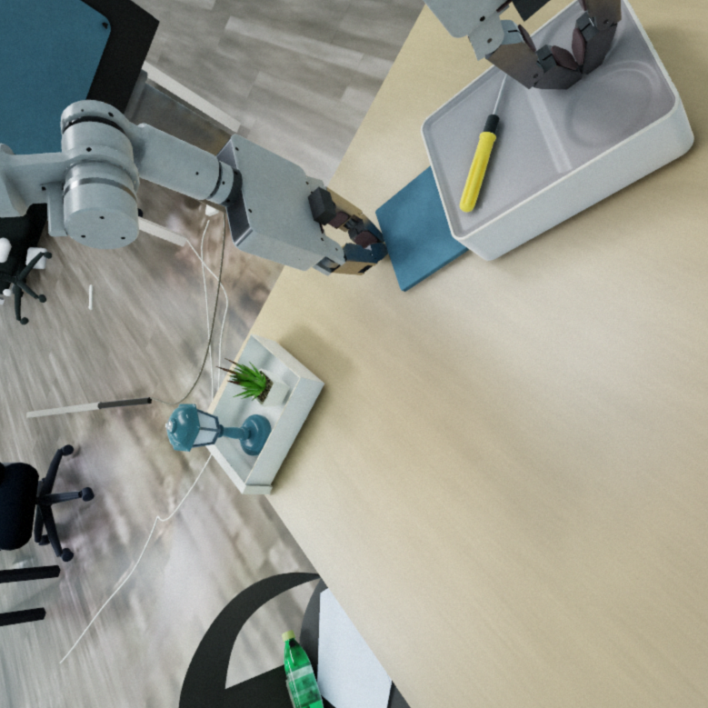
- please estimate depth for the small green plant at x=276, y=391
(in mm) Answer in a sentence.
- The depth of the small green plant at x=276, y=391 is 918 millimetres.
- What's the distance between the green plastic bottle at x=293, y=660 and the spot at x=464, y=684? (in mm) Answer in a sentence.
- The green plastic bottle at x=293, y=660 and the spot at x=464, y=684 are 745 millimetres apart.
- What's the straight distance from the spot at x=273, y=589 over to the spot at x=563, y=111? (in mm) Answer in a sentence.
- The spot at x=563, y=111 lies at a distance from the spot at x=273, y=589 of about 1135 millimetres.
